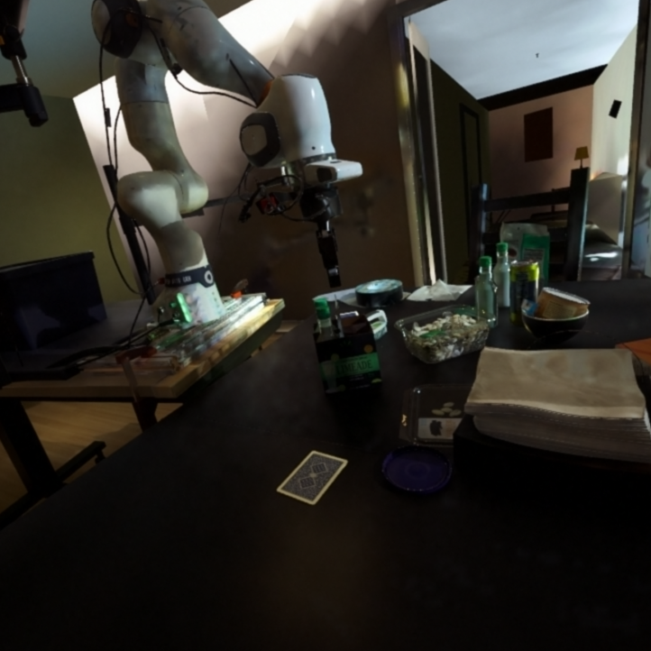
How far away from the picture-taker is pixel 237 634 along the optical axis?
34.7 cm

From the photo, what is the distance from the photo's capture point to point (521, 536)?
393mm

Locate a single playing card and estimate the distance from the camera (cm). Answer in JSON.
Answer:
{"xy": [304, 483], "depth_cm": 51.4}

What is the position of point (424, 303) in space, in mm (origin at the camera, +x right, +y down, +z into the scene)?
(298, -67, 1163)

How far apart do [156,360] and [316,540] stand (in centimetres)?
56.8

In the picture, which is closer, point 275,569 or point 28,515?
point 275,569

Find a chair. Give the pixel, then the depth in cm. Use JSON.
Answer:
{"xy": [575, 244], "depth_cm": 135.4}

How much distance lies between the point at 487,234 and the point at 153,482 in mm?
1496

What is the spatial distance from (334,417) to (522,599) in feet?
1.204

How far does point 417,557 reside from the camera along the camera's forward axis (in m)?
0.389

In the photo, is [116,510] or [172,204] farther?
[172,204]

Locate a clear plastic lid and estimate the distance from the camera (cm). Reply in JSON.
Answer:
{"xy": [420, 433], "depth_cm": 56.9}

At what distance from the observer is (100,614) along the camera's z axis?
387mm

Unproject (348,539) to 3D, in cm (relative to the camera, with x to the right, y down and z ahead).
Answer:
(2.5, 23.7, 42.3)

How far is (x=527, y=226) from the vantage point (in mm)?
964

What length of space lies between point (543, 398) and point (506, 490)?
118 mm

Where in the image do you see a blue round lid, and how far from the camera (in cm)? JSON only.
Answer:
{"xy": [431, 470], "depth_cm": 49.9}

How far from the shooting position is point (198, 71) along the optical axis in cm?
71.9

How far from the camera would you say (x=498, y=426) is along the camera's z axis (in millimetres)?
480

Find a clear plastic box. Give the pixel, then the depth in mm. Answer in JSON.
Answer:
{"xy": [443, 337], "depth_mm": 753}

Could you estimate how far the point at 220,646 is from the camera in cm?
34.0

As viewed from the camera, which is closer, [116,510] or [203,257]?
[116,510]
